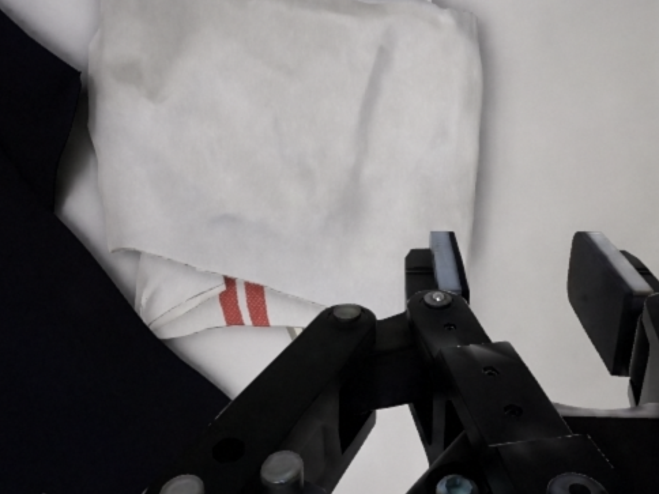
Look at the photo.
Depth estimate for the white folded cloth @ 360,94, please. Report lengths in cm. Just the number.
25
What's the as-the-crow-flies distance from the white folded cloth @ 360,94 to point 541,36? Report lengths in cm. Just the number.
8
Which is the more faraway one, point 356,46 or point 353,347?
point 356,46
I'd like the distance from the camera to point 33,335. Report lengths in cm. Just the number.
34
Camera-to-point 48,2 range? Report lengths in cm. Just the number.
27
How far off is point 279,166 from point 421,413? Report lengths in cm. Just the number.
17
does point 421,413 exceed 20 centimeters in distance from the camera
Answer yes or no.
no
